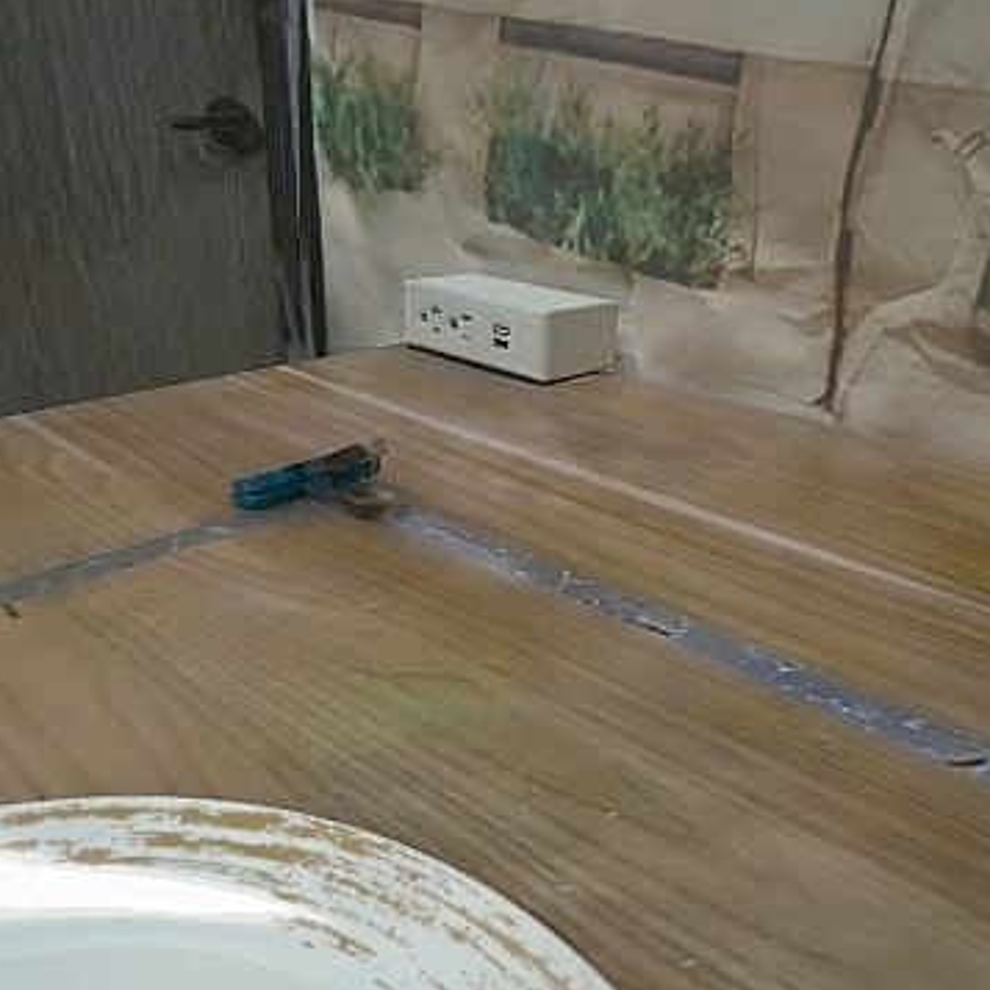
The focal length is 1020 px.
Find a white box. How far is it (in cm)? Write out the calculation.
Position in the image: (447, 309)
Edge pixels: (404, 309), (614, 351)
Size in the image = sqrt((614 - 404)**2 + (351 - 309)**2) = 214 px
Actual size ~ 15.3 cm
Distance from the camera = focal length * actual size / size in the image = 1020 * 15.3 / 214 = 72.9 cm
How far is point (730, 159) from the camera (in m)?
0.57
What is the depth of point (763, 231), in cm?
57.8
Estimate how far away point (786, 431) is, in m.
0.58
